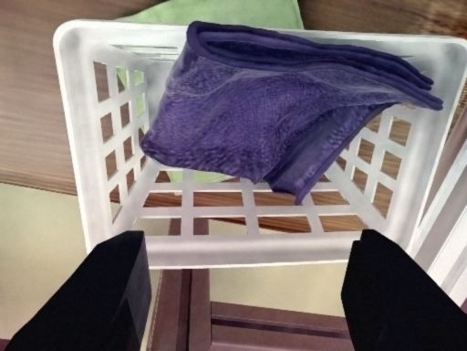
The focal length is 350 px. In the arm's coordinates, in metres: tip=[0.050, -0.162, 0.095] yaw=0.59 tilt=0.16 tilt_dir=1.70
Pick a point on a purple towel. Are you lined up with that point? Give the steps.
Purple towel: pixel (263, 97)
Where the gripper would land: (226, 140)
Error right in the image ≈ 0.017 m
Error up in the image ≈ 0.024 m
Image right, in the arm's axes = (cos(yaw), sin(yaw)) = (cos(0.59), sin(0.59)) = (0.831, 0.556)
Image up, in the arm's axes = (-sin(yaw), cos(yaw)) = (-0.556, 0.831)
Move = error right * image right + error up * image up = 0.017 * (0.831, 0.556) + 0.024 * (-0.556, 0.831) = (0.001, 0.029) m
New position = tip + move = (0.050, -0.162) + (0.001, 0.029) = (0.051, -0.133) m
Distance to move = sqrt(0.001^2 + 0.029^2) = 0.029 m
Lined up (within 0.02 m)? 0.029 >= 0.02, so no
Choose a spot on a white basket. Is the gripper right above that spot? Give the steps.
White basket: pixel (74, 62)
Where the gripper would land: (226, 140)
Error right in the image ≈ -0.055 m
Error up in the image ≈ 0.044 m
Image right, in the arm's axes = (cos(yaw), sin(yaw)) = (cos(0.59), sin(0.59)) = (0.831, 0.556)
Image up, in the arm's axes = (-sin(yaw), cos(yaw)) = (-0.556, 0.831)
Move = error right * image right + error up * image up = -0.055 * (0.831, 0.556) + 0.044 * (-0.556, 0.831) = (-0.070, 0.006) m
New position = tip + move = (0.050, -0.162) + (-0.070, 0.006) = (-0.020, -0.156) m
Distance to move = sqrt((-0.070)^2 + 0.006^2) = 0.070 m
Lined up (within 0.02 m)? 0.070 >= 0.02, so no
